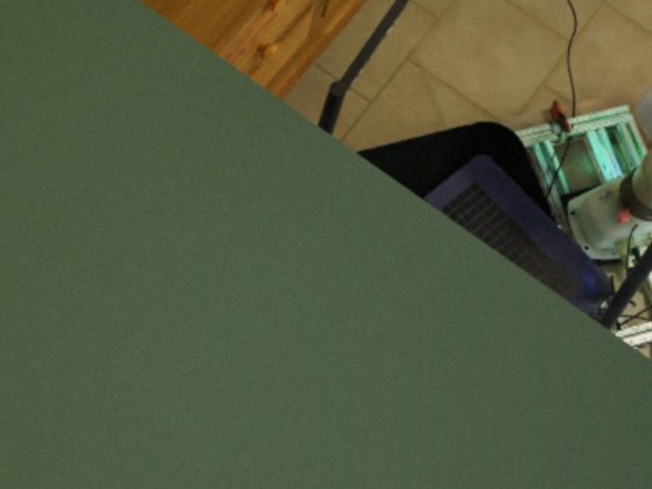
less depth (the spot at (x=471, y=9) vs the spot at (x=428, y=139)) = spot at (x=428, y=139)
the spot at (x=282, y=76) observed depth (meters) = 5.11
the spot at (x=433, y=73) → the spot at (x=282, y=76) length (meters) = 0.41
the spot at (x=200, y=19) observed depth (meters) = 4.26
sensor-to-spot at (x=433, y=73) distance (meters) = 5.28
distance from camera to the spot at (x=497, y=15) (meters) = 5.38
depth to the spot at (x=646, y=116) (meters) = 4.00
